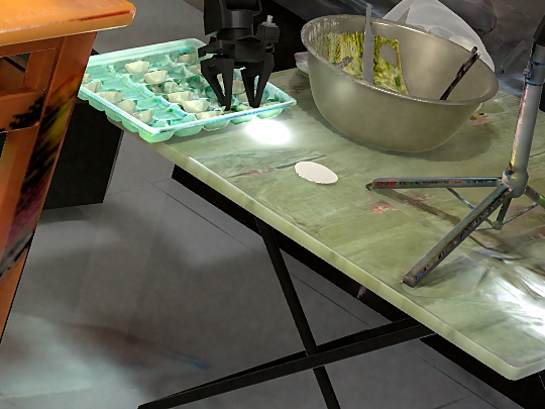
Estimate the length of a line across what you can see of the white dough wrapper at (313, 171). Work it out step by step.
Physical size ≈ 6.6 cm
Edge pixels: (294, 165), (336, 179)
Size in the image = √((336 − 294)² + (179 − 165)²) = 44 px
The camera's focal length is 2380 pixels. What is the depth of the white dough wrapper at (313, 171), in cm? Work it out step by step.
Depth = focal length × physical size / size in the image = 2380 × 6.6 / 44 = 357.0 cm
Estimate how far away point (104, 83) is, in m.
3.59
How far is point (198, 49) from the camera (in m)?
3.62
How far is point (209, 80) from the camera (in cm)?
360.9
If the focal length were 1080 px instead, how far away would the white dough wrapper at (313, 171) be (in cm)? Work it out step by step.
Depth = focal length × physical size / size in the image = 1080 × 6.6 / 44 = 162.0 cm
